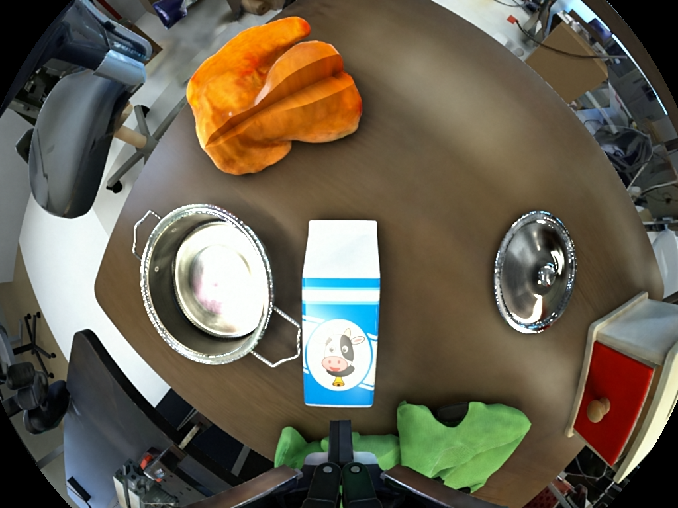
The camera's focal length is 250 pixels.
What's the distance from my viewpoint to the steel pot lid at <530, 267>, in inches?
6.0

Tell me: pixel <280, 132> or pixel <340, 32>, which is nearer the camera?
pixel <280, 132>

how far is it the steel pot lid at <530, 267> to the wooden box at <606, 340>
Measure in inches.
5.1

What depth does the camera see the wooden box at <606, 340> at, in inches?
5.2

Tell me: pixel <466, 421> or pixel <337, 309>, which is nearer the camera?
pixel <337, 309>

